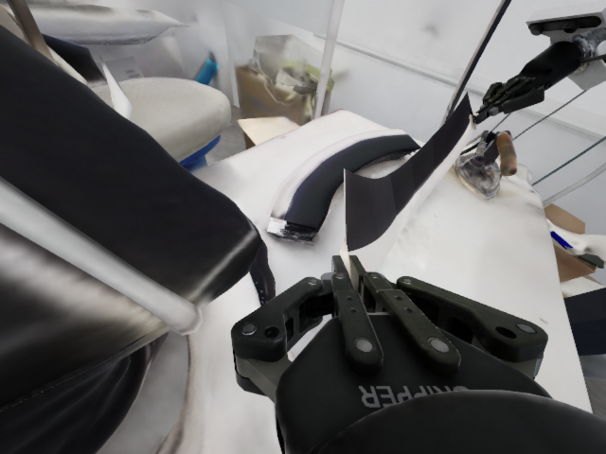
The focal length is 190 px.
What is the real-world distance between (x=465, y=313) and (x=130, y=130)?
0.177m

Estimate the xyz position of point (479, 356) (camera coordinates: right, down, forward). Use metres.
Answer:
(0.062, 0.046, 0.067)

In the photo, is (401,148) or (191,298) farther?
(401,148)

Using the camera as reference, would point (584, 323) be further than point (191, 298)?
Yes

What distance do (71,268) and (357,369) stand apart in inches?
4.24

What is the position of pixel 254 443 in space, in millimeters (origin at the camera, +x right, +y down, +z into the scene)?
(-41, 183, 161)

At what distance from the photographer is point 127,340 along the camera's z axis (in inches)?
3.51

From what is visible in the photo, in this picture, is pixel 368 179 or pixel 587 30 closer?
pixel 368 179

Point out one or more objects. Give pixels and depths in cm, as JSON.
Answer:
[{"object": "black cord", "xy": [503, 10], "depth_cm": 43.6}, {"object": "clothes iron", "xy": [474, 171], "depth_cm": 62.5}]

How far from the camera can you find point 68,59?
0.934ft

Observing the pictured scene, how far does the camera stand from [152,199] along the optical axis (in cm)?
8.5

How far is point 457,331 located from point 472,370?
48 mm

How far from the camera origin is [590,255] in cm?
75.7

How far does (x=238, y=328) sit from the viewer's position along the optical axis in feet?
0.258

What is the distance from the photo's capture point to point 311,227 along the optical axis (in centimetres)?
34.2

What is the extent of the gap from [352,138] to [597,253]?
1111 mm

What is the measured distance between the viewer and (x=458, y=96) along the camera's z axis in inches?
22.28

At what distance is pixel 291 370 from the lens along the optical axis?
0.210 feet
